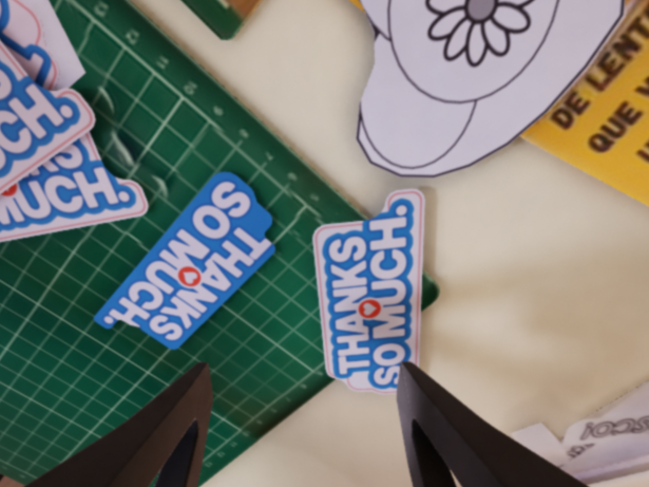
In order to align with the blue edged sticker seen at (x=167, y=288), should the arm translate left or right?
left
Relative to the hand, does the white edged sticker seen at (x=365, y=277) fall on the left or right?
right
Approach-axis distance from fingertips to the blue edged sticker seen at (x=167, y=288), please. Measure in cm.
3.7
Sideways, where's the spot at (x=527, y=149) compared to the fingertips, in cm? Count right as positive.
+7.1
